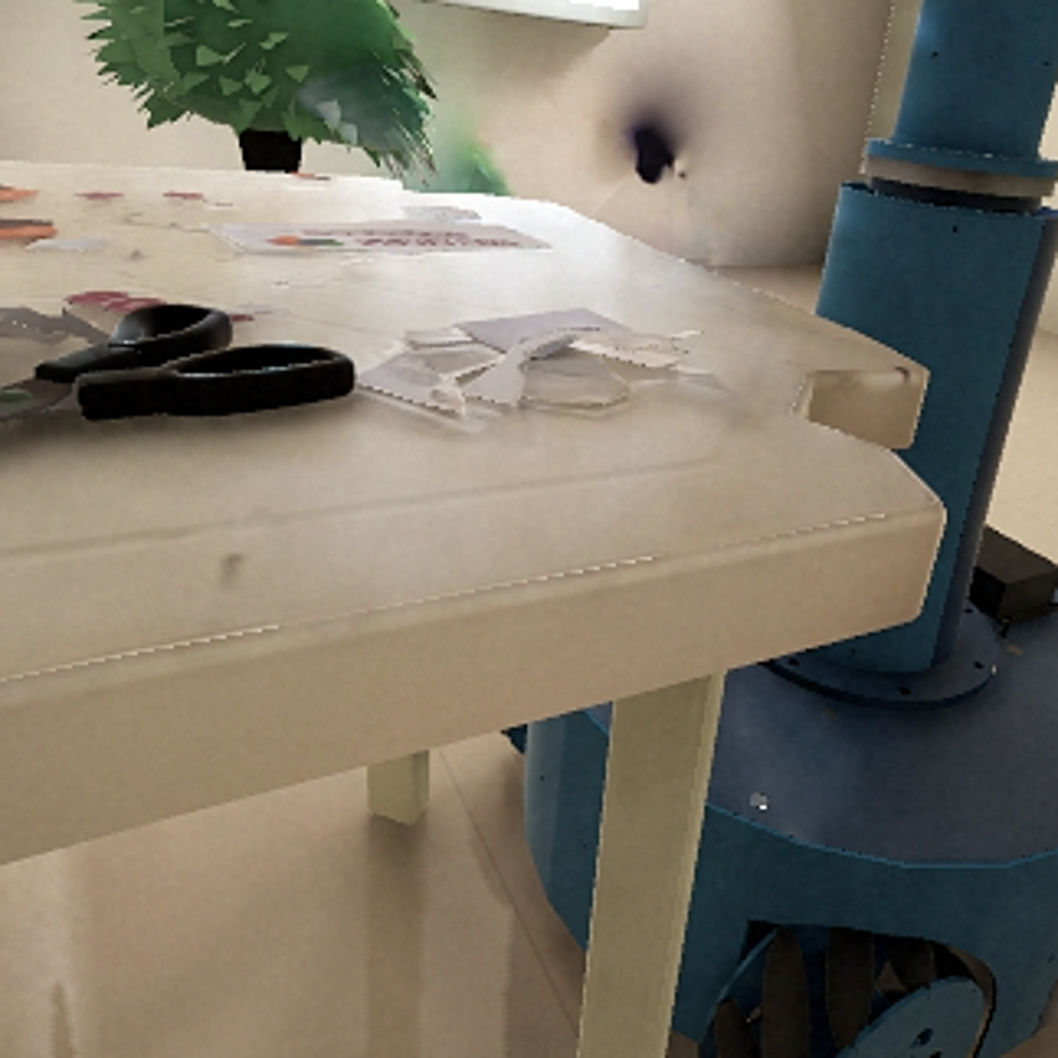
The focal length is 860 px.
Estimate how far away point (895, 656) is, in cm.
68.8
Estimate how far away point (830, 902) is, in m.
0.548
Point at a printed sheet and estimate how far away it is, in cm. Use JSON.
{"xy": [512, 240], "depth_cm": 50.7}
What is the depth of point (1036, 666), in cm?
73.8
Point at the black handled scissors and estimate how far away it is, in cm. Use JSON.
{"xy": [149, 345], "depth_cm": 24.7}
